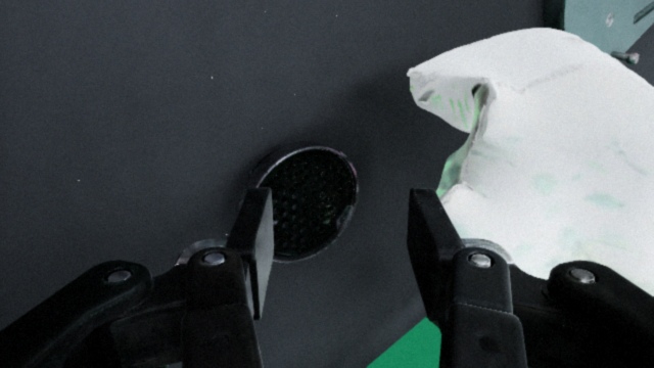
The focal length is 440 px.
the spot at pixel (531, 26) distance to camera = 41.1 centimetres.
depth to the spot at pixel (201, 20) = 25.4 centimetres.
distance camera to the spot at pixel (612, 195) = 19.4 centimetres.
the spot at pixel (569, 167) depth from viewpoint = 19.8 centimetres.
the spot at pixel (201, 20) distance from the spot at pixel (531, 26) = 31.1 centimetres.
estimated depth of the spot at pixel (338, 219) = 33.9 centimetres.
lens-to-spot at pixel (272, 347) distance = 39.9 centimetres.
